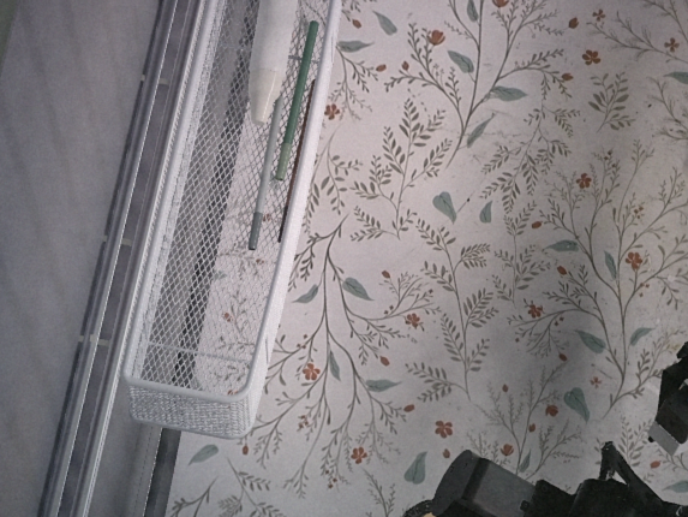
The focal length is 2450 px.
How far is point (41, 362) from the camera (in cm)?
162.2
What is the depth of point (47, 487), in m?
1.75
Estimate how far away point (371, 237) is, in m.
2.29
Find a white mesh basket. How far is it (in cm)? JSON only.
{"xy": [285, 257], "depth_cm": 181.4}
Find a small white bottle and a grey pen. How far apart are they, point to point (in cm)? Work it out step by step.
Small white bottle: pixel (277, 12), depth ≈ 195.5 cm
Grey pen: pixel (265, 177), depth ≈ 193.0 cm
Offset across the image ≈ 13.2 cm
Depth offset = 195.5 − 193.0 = 2.5 cm
Straight-line distance = √(offset across the image² + depth offset²) = √(13.2² + 2.5²) = 13.4 cm
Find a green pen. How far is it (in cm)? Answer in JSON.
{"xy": [280, 170], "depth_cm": 193.2}
